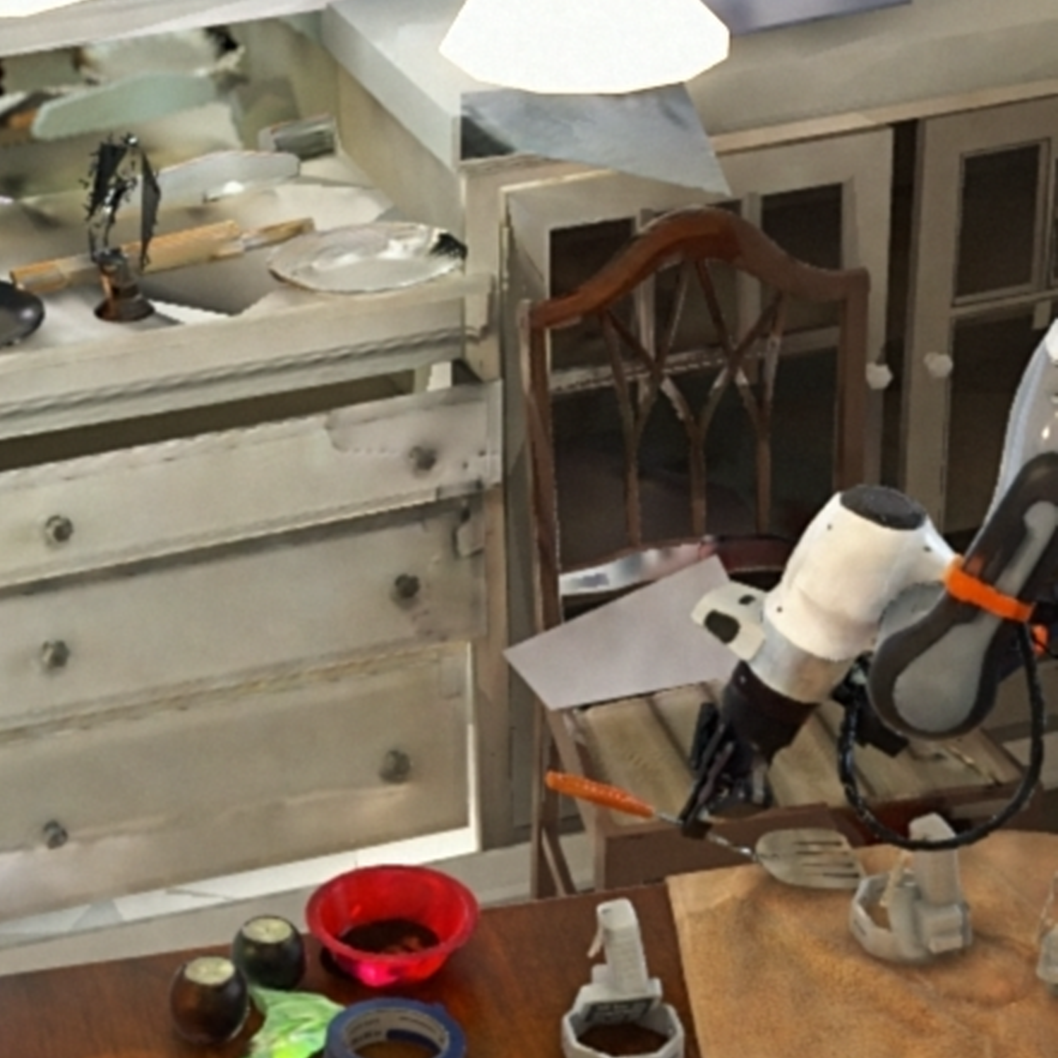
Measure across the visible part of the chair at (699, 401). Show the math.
True size ≈ 42.4 cm
Edges: (687, 206), (709, 558)
Size in the image = √((709 - 687)² + (558 - 206)²) = 353 px
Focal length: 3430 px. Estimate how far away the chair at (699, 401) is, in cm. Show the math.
Depth = focal length × true size / size in the image = 3430 × 42.4 / 353 = 412.0 cm
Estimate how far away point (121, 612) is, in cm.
398.1
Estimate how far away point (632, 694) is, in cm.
388.2
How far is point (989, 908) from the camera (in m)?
2.902
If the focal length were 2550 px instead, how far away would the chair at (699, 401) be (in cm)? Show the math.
Depth = focal length × true size / size in the image = 2550 × 42.4 / 353 = 306.3 cm
